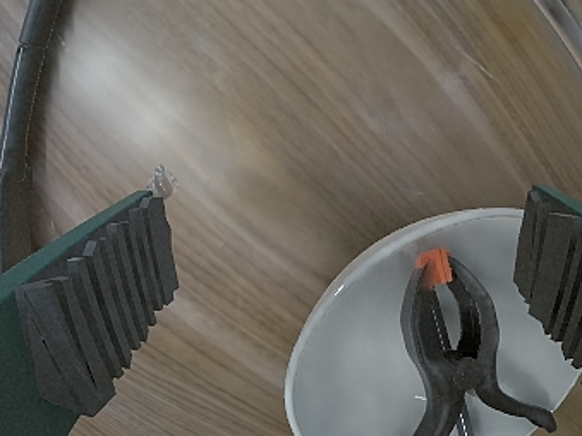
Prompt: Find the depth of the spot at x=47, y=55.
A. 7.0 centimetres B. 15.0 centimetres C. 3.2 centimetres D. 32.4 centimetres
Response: B

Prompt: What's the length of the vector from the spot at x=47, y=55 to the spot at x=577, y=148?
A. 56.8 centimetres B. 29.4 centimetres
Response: B

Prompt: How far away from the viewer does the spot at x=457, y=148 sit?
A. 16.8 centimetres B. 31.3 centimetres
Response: A

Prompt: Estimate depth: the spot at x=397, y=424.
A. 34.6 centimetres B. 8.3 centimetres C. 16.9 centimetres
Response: C

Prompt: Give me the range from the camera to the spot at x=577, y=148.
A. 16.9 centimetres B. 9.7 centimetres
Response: A

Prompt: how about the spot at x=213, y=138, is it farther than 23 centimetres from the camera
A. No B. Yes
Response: A

